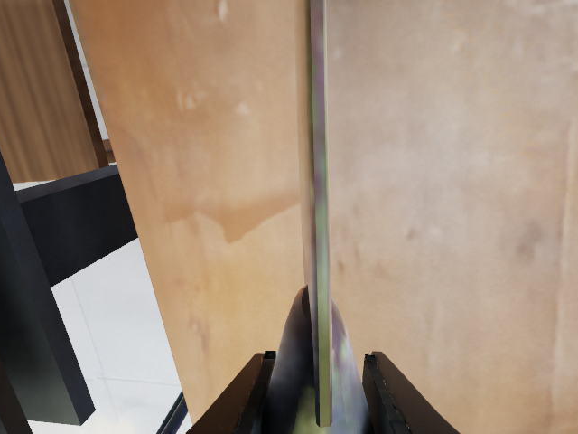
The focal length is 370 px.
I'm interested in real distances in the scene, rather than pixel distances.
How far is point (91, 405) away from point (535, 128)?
0.929 ft

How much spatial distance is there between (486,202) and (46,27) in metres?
0.49

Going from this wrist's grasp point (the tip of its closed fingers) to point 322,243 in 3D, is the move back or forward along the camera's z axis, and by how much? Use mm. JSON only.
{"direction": "back", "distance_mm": 51}

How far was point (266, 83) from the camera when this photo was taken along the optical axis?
0.507 feet

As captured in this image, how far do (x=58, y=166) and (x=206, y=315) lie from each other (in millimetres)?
395

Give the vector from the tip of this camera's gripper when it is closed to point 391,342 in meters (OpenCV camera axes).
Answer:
(0.042, 0.022, 0.085)

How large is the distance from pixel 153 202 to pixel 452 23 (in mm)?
151

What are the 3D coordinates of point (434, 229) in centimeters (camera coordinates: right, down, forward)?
(6.2, 0.5, 15.5)

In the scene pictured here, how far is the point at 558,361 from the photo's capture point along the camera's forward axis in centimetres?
15.9

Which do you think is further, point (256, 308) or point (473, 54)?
point (256, 308)

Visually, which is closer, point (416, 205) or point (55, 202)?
point (416, 205)

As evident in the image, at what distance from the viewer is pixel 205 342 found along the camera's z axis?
0.684 ft

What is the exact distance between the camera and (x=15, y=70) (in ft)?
1.50

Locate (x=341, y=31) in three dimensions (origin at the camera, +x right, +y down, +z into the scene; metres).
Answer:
(0.020, -0.071, 0.141)

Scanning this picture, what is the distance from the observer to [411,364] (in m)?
0.18

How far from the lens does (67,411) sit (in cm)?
23.1

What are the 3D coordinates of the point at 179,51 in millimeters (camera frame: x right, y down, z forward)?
(-46, -70, 160)

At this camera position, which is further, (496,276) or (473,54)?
(496,276)

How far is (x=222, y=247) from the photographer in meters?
0.19

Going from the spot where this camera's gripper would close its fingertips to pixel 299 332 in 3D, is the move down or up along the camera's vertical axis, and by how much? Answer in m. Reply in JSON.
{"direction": "up", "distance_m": 0.022}

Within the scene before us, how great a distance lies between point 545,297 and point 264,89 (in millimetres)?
148

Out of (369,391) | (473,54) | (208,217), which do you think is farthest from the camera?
(208,217)

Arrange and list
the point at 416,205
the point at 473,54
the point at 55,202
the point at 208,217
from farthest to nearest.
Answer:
the point at 55,202, the point at 208,217, the point at 416,205, the point at 473,54

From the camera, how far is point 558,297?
15.0 cm

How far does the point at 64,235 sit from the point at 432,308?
23.4 cm

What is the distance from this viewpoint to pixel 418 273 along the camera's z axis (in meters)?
0.16

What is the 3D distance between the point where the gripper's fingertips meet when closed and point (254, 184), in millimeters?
97
